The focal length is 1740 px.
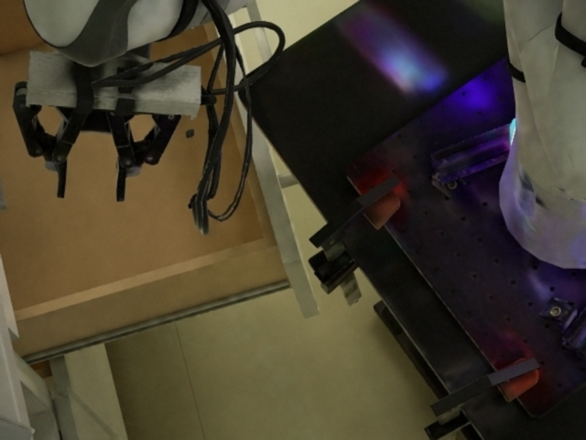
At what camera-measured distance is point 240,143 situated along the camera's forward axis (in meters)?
1.865

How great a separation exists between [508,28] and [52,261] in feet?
2.679

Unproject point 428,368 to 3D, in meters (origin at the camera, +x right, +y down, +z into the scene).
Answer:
(0.182, 0.200, 2.345)

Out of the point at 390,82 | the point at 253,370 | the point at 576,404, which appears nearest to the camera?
the point at 576,404

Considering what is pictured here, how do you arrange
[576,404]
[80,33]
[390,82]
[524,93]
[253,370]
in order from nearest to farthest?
[80,33], [524,93], [576,404], [390,82], [253,370]

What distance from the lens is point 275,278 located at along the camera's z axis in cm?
192.2

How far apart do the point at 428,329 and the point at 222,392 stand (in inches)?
32.50

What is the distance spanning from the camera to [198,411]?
2.401m

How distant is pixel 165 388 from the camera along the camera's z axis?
7.928 feet

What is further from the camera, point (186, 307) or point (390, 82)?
point (186, 307)

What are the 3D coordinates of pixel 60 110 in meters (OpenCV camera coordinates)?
(-0.190, -0.090, 1.424)

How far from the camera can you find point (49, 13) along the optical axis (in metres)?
1.194

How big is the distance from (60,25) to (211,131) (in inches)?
8.78

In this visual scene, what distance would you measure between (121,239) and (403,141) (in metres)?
0.456

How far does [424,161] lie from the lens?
166.5cm

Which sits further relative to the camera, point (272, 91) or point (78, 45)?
point (272, 91)

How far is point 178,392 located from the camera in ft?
7.914

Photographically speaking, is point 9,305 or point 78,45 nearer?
point 78,45

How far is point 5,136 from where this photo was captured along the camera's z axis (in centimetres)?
205.7

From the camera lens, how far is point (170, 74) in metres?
1.327

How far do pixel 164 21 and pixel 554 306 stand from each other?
54.6cm

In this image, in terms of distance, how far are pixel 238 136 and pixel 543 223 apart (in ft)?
1.476

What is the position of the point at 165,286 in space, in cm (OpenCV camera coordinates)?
(-13.6, 7.1, 184.9)
